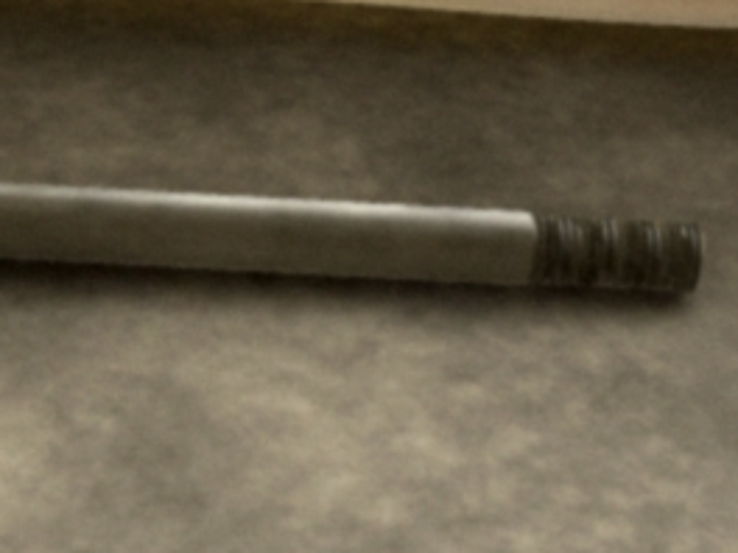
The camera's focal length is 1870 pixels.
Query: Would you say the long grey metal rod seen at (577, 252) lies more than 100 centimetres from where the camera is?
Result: no
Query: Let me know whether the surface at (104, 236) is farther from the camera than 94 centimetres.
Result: no
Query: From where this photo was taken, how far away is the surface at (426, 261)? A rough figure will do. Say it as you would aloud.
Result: fifty-two centimetres
